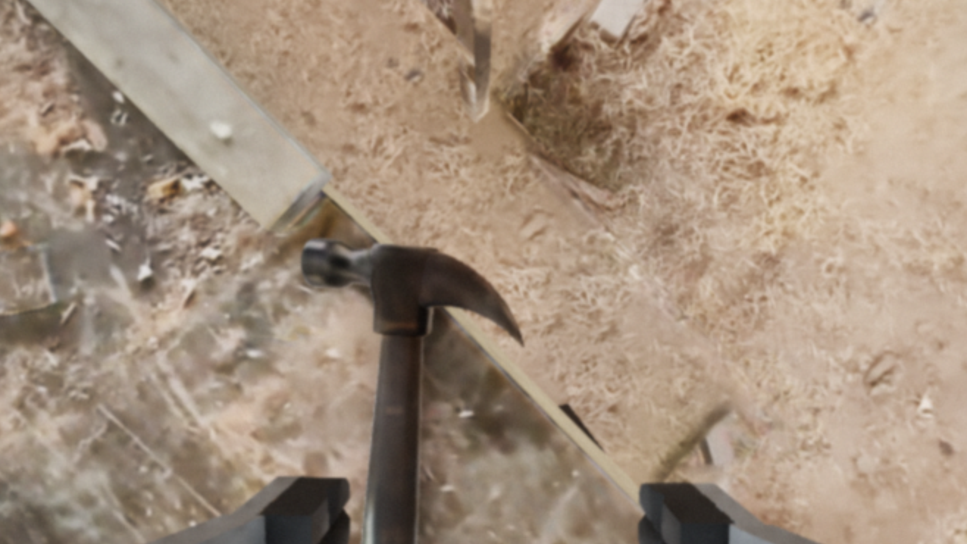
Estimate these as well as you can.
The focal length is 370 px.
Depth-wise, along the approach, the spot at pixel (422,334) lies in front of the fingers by 12.0 cm.
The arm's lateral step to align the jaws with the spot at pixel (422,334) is 3.8 cm left.
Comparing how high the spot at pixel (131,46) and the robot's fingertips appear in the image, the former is higher.
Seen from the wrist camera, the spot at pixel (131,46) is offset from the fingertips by 20.5 cm left.
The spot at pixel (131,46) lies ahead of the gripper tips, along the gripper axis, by 12.9 cm.
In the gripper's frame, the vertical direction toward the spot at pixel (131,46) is up.
